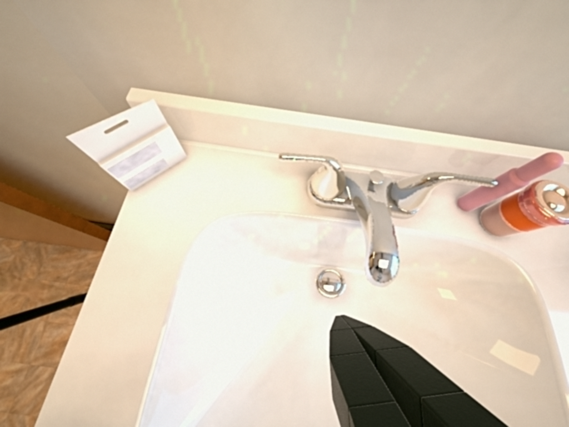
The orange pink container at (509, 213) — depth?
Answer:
The orange pink container at (509, 213) lies at roughly 26.7 centimeters from the camera.
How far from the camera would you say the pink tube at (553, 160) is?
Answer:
From the lens, the pink tube at (553, 160) is about 21.2 centimeters away.
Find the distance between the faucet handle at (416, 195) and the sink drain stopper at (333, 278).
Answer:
The Euclidean distance from the faucet handle at (416, 195) to the sink drain stopper at (333, 278) measures 20.0 centimeters.
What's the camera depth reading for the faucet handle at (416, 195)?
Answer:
In camera coordinates, the faucet handle at (416, 195) has a depth of 26.7 centimeters.
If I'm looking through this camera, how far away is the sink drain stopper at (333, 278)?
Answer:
As far as I can tell, the sink drain stopper at (333, 278) is 40.2 centimeters from the camera.
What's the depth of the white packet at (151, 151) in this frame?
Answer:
In camera coordinates, the white packet at (151, 151) has a depth of 26.7 centimeters.
